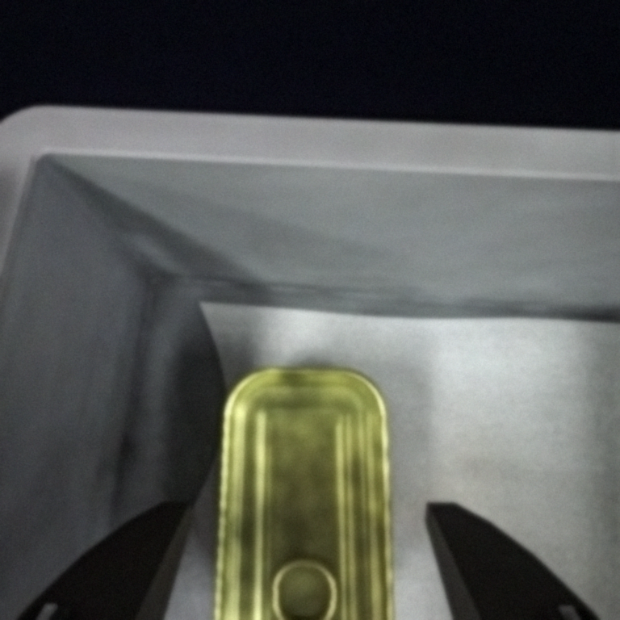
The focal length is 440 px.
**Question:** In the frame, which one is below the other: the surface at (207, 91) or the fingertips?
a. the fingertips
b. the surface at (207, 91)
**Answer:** a. the fingertips

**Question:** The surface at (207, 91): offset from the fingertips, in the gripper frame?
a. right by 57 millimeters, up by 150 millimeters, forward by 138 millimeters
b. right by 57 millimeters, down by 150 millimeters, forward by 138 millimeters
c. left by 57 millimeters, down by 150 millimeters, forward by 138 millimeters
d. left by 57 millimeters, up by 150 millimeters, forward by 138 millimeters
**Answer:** d. left by 57 millimeters, up by 150 millimeters, forward by 138 millimeters

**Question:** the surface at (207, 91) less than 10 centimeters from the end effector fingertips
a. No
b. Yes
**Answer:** a. No

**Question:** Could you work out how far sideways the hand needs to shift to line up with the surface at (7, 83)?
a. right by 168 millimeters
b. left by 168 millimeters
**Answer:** b. left by 168 millimeters

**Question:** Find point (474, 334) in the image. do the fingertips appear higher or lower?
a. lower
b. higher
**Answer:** a. lower

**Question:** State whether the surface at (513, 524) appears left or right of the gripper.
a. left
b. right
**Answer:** b. right

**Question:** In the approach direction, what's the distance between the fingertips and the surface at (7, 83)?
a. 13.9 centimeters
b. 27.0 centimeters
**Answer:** a. 13.9 centimeters

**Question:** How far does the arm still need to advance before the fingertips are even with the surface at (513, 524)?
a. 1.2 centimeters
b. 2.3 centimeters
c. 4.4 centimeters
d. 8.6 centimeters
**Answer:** b. 2.3 centimeters

